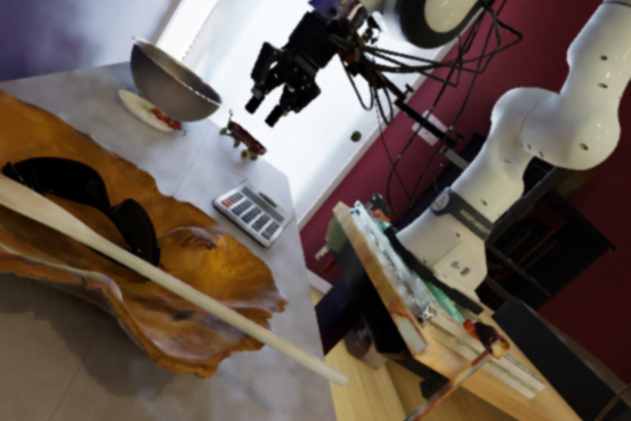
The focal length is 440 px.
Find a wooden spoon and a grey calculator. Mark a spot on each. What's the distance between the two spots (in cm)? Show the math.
Wooden spoon: pixel (23, 200), depth ≈ 28.1 cm
Grey calculator: pixel (245, 217), depth ≈ 61.9 cm
Offset in the image plane ≈ 12.4 cm
Depth offset = 61.9 - 28.1 = 33.8 cm
Total distance = sqrt(offset in the image plane^2 + depth offset^2) = sqrt(12.4^2 + 33.8^2) = 36.0 cm
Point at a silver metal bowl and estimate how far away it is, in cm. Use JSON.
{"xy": [159, 81], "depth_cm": 74.1}
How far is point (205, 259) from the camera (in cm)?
38.9
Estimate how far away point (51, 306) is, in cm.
28.6
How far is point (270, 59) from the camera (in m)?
0.665
